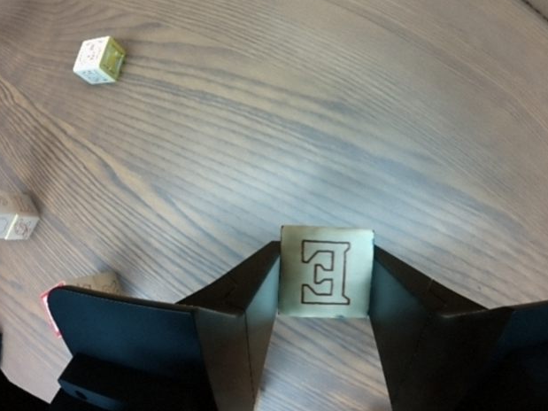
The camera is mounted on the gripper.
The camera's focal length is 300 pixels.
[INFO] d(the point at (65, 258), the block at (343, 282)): 238 millimeters
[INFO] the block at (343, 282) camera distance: 90 millimeters
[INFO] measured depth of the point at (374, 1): 204 millimeters
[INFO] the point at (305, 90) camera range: 203 millimeters
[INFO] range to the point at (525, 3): 191 millimeters
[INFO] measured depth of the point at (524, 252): 180 millimeters
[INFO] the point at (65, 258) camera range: 212 millimeters
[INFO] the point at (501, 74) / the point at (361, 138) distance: 155 millimeters
